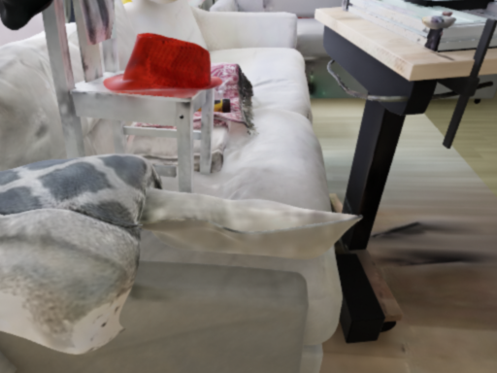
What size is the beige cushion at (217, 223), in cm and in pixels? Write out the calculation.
Real size ≈ 26.9 cm
Edge pixels: (140, 215), (340, 237)
Size in pixels = √((340 − 140)² + (237 − 215)²) = 201 px
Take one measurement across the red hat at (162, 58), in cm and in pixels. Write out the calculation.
Real size ≈ 10.5 cm
Edge pixels: (162, 36), (162, 89)
Size in pixels = 89 − 36 = 53 px
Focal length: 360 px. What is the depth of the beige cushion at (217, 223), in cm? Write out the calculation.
Distance = focal length × real size / size in pixels = 360 × 26.9 / 201 = 48.2 cm
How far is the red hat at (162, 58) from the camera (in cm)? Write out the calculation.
Distance = focal length × real size / size in pixels = 360 × 10.5 / 53 = 71.3 cm
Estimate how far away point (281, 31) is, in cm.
209.2
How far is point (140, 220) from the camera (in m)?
0.502
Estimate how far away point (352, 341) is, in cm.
106.9
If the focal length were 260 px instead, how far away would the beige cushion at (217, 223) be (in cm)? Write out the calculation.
Distance = focal length × real size / size in pixels = 260 × 26.9 / 201 = 34.8 cm
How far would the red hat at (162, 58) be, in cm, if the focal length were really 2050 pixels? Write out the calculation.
Distance = focal length × real size / size in pixels = 2050 × 10.5 / 53 = 406.1 cm
